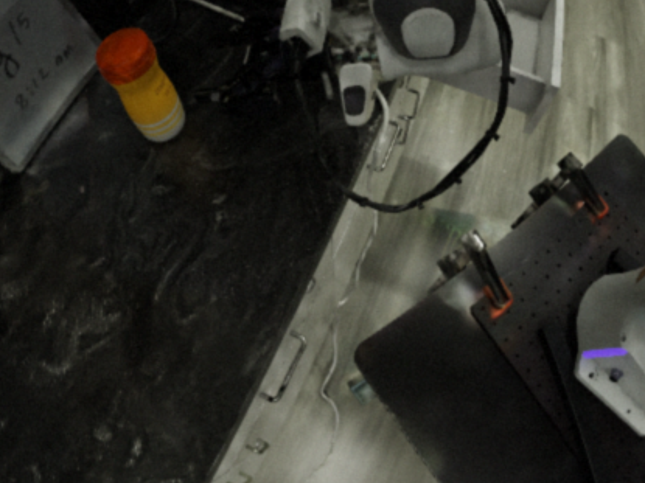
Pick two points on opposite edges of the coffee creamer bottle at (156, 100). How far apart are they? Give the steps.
Real size ≈ 7.1 cm
Opposite edges: (130, 116), (175, 89)
Apparent size = √((175 - 130)² + (116 - 89)²) = 52 px
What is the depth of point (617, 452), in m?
0.369
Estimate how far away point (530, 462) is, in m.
0.397
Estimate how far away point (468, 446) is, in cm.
41.9
